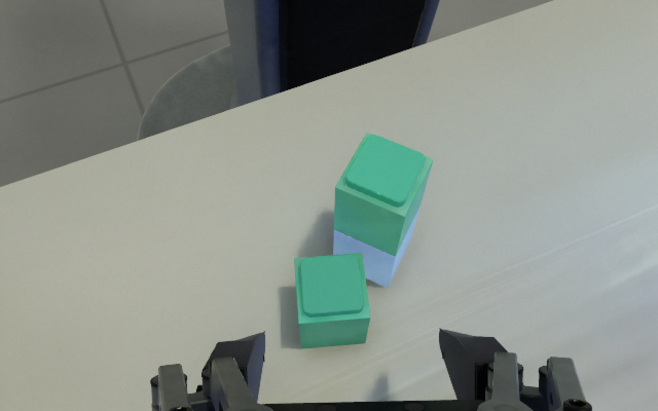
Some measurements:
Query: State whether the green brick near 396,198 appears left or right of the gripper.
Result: Right.
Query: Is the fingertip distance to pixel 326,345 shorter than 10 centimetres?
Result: Yes.
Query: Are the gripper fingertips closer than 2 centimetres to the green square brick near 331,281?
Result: No.
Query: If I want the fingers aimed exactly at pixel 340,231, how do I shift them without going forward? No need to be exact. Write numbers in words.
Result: Left by zero centimetres / up by three centimetres.
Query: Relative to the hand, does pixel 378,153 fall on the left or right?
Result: Right.
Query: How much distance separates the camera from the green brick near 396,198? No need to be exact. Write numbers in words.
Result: Twenty-four centimetres.
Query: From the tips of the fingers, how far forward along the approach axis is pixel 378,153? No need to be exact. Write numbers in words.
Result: Two centimetres.
